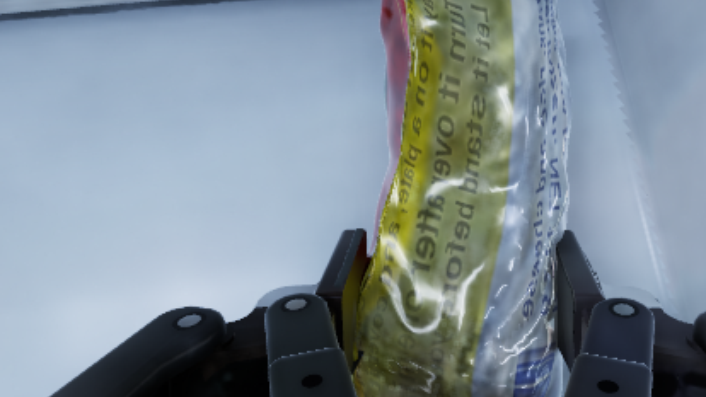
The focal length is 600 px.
<question>Quick one: depth of the snack pack at (480, 200)?</question>
<answer>15.2 centimetres from the camera.</answer>
<question>what is distance of pixel (231, 222) to the camera</question>
<answer>21.4 centimetres.</answer>
<question>Measure how far the snack pack at (480, 200) and pixel (99, 128) are from each other.</question>
<answer>Estimated: 14.0 centimetres.</answer>
<question>Find how much deeper pixel (99, 128) is than pixel (703, 278) in this image.</question>
<answer>5.0 centimetres, approximately.</answer>
<question>At what distance from the camera does pixel (229, 130) appear?</question>
<answer>The camera is 22.1 centimetres from pixel (229, 130).</answer>
<question>depth from camera for pixel (166, 304)</question>
<answer>The camera is 21.1 centimetres from pixel (166, 304).</answer>
<question>camera to pixel (118, 341) distance pls</question>
<answer>The depth is 21.0 centimetres.</answer>
<question>What's the straight distance from pixel (229, 130) over to pixel (166, 304)?</question>
<answer>About 6.0 centimetres, straight-line.</answer>
